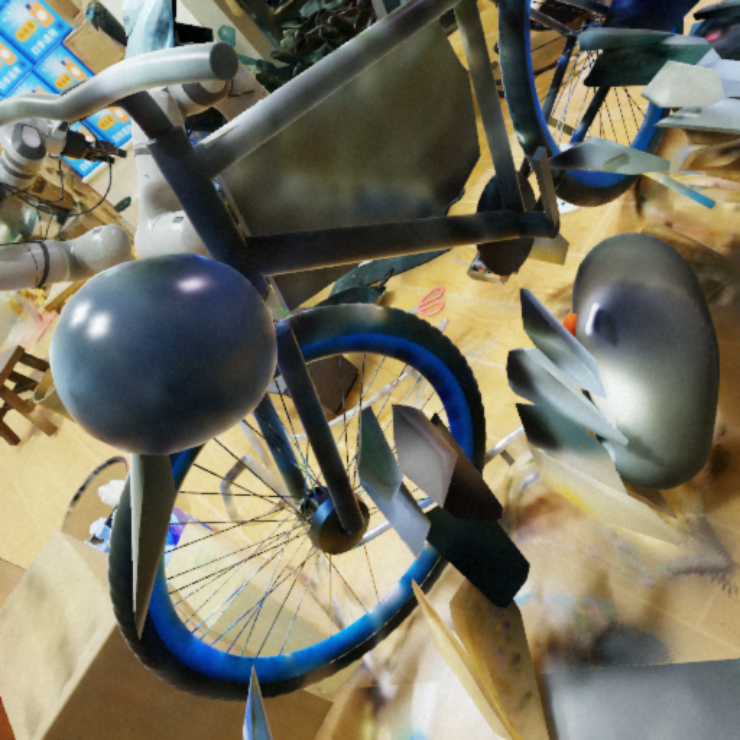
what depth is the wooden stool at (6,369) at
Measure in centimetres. Approximately 274.7 centimetres.
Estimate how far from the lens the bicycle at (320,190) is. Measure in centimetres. Approximately 91.9 centimetres.
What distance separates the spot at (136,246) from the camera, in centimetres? Approximately 153.9 centimetres.
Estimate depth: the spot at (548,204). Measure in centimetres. Approximately 111.9 centimetres.
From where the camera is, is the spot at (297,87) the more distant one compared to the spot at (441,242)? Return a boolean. False
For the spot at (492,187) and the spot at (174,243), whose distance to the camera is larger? The spot at (174,243).
